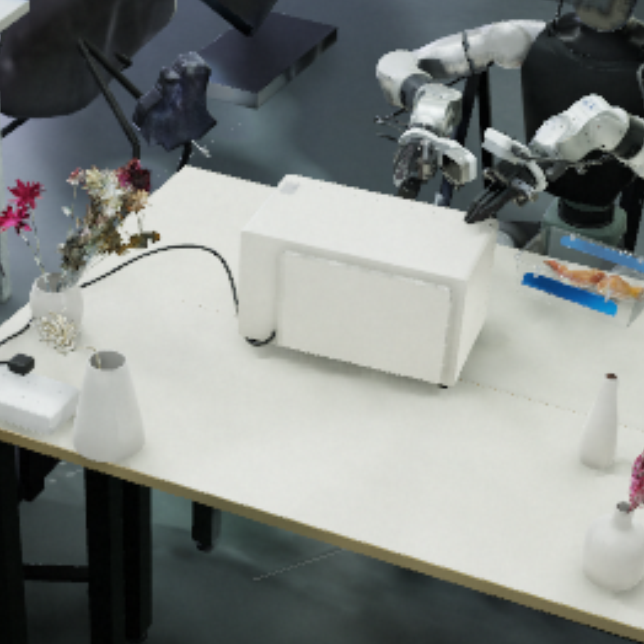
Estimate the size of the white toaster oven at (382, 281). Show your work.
Real span ≈ 34.6 cm
Endpoints: (240, 247), (486, 307)
Span in the image = √((486 − 240)² + (307 − 247)²) = 253 px
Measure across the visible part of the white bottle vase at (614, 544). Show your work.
Real span ≈ 10.2 cm
Endpoints: (614, 503), (614, 589)
Span in the image = 589 − 503 = 86 px
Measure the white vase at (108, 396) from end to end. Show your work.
Real span ≈ 13.9 cm
Endpoints: (108, 349), (108, 462)
Span in the image = 462 − 349 = 113 px
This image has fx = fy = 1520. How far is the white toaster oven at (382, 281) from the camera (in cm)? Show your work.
Depth = focal length × real span / span in the image = 1520 × 34.6 / 253 = 207.9 cm
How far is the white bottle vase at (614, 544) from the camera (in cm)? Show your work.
Depth = focal length × real span / span in the image = 1520 × 10.2 / 86 = 180.3 cm
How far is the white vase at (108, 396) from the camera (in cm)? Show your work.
Depth = focal length × real span / span in the image = 1520 × 13.9 / 113 = 187.0 cm
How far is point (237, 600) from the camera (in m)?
2.814
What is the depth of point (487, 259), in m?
2.069
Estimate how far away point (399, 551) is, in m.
1.781
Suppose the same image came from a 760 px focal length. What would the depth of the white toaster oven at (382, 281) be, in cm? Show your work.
Depth = focal length × real span / span in the image = 760 × 34.6 / 253 = 103.9 cm
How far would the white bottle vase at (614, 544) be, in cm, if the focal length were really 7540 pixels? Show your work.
Depth = focal length × real span / span in the image = 7540 × 10.2 / 86 = 894.3 cm
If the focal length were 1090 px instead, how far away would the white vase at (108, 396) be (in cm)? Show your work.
Depth = focal length × real span / span in the image = 1090 × 13.9 / 113 = 134.1 cm
